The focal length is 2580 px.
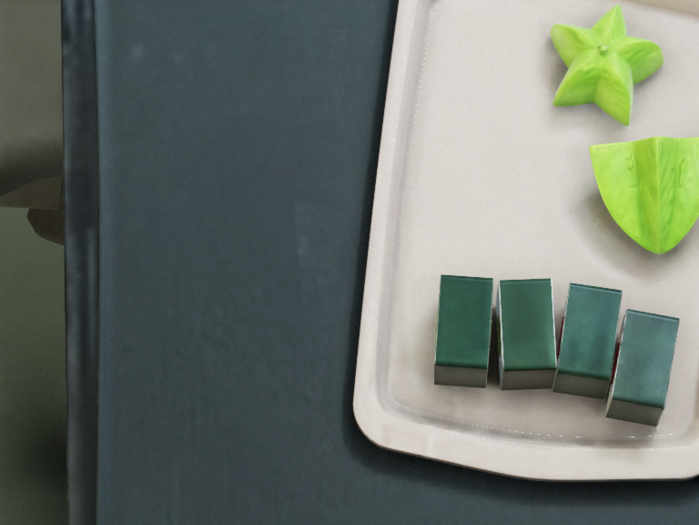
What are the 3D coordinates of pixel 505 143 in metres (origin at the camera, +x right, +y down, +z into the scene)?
(0.065, -0.049, 1.072)

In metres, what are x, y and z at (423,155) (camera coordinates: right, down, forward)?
(0.031, -0.044, 1.072)

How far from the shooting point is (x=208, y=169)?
3.529 feet

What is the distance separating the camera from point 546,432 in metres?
1.04

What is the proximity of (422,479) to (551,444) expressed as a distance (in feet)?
0.18

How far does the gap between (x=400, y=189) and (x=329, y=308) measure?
5.7 centimetres

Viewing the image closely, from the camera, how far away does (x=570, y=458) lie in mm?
1024

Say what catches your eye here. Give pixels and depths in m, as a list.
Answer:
- green sushi slice [599, 324]: 1.012 m
- green star shaped slice [597, 56]: 1.051 m

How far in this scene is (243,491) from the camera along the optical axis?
1038 millimetres

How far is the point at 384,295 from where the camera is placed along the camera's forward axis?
41.27 inches

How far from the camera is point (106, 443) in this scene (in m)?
1.04

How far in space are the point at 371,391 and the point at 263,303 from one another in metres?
0.06

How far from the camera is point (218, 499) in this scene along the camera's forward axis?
103.7 cm

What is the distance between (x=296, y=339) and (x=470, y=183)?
9.7 cm

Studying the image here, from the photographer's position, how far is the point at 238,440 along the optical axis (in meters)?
1.04
